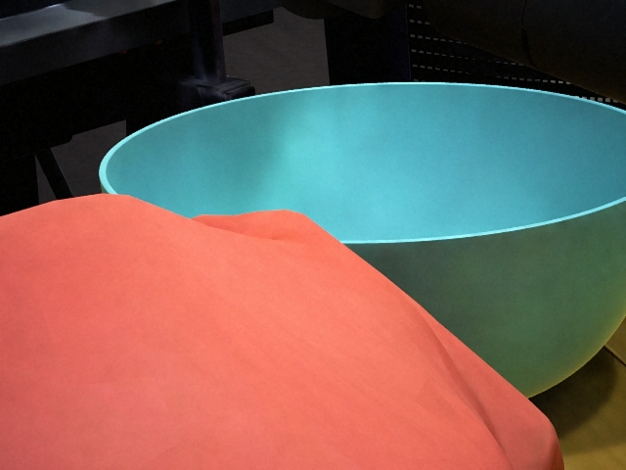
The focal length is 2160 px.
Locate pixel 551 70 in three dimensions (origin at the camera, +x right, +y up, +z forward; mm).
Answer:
(87, 60, 785)

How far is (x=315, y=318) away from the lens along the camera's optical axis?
1.504 ft

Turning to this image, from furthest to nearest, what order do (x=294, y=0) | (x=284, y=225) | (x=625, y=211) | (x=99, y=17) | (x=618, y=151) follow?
(x=99, y=17) → (x=294, y=0) → (x=618, y=151) → (x=625, y=211) → (x=284, y=225)

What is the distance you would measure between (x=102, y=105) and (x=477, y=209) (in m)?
0.39

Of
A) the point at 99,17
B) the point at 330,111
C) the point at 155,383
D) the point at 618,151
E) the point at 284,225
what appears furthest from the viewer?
the point at 99,17

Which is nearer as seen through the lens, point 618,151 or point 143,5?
point 618,151

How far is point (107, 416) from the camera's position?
0.40 m

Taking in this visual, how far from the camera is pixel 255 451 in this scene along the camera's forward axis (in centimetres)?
40.1

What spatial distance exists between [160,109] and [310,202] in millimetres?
319

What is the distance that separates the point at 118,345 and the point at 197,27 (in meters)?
0.60

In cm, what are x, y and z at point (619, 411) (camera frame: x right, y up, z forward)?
(8.9, -5.1, 62.7)

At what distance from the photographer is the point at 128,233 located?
436 mm

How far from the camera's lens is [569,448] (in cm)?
60.4

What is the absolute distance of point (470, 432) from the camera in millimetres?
461

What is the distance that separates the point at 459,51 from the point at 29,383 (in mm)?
620

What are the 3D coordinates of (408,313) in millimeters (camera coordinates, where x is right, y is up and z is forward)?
(22, -18, 493)

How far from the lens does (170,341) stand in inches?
16.37

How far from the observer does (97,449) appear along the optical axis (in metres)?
0.40

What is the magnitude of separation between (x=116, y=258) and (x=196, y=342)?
0.087 feet

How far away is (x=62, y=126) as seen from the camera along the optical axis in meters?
1.04

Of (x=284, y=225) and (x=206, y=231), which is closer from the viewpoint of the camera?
(x=206, y=231)

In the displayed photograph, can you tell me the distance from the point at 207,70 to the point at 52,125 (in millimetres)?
84

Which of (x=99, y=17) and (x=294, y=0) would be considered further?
(x=99, y=17)
